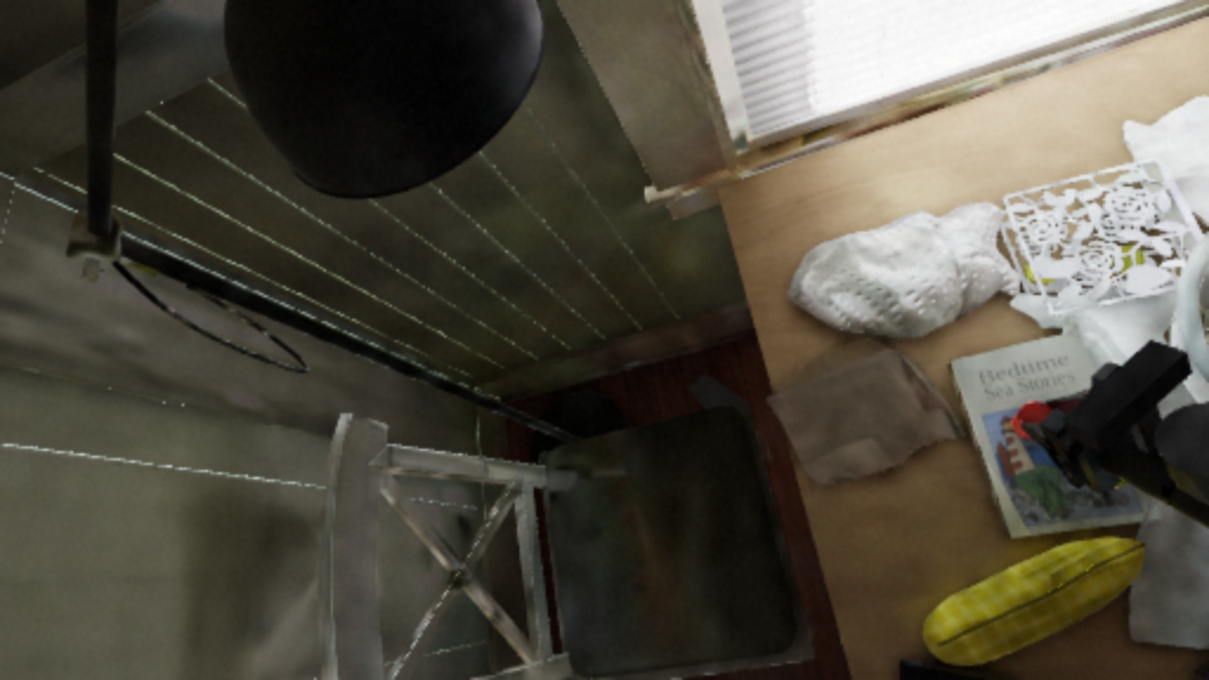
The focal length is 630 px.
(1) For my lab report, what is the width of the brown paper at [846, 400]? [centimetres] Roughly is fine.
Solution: ~18 cm
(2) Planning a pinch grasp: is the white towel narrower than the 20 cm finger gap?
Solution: yes
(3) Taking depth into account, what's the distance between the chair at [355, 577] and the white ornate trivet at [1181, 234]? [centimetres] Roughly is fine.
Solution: ~102 cm
